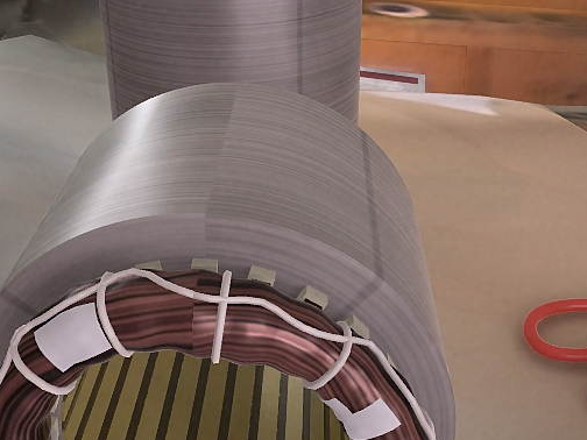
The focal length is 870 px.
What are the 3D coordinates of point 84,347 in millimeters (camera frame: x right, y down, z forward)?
(-52, 31, 214)

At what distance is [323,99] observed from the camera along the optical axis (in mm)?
513

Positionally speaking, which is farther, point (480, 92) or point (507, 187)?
point (480, 92)

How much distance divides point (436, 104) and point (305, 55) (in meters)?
0.253

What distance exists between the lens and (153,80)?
1.628 ft

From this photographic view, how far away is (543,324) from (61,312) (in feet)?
0.955

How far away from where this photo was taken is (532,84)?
6.284ft

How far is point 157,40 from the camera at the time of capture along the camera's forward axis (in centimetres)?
48.2

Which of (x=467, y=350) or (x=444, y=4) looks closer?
(x=467, y=350)

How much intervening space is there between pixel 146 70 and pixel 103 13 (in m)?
0.051

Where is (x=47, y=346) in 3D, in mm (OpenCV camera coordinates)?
(-61, 31, 216)

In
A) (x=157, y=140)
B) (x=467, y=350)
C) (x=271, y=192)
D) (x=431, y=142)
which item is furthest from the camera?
(x=431, y=142)

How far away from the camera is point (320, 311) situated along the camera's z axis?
224 mm

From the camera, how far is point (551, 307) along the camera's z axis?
0.441 meters

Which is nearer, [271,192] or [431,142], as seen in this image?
[271,192]

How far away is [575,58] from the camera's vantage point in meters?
1.889

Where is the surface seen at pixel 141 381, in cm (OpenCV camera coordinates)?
(-5.6, 6.0, 32.2)

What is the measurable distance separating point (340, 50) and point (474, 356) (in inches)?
7.88

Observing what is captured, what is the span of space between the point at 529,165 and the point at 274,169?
39.9 centimetres

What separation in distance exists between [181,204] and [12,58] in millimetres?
625

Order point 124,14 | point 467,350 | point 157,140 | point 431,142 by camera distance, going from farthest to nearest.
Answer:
point 431,142 → point 124,14 → point 467,350 → point 157,140

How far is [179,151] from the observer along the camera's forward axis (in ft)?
0.857

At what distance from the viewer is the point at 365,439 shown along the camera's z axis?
0.731 ft
